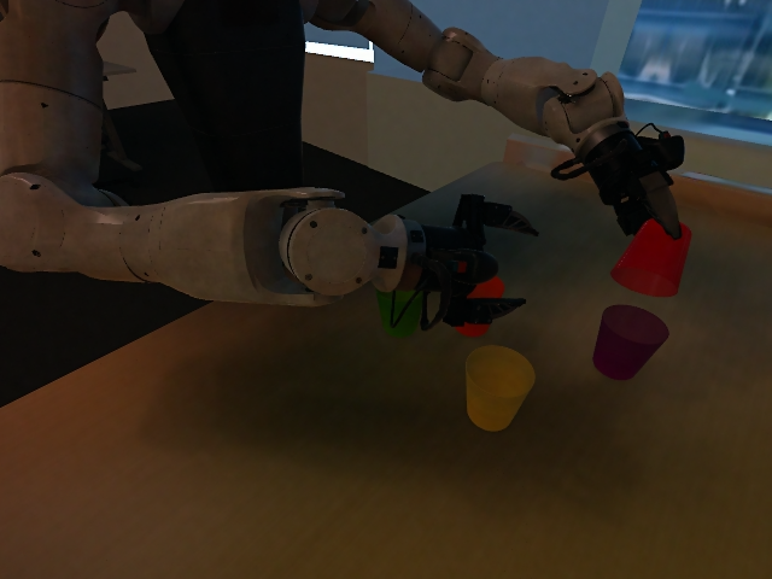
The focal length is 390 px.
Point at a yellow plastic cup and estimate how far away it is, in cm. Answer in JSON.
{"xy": [506, 376], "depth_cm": 49.3}
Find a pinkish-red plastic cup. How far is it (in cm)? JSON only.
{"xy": [653, 267], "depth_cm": 47.4}
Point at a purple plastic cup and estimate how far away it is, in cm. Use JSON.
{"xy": [635, 334], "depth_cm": 54.9}
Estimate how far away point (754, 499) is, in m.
0.410
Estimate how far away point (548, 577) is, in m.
0.357
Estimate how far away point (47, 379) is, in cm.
149.3
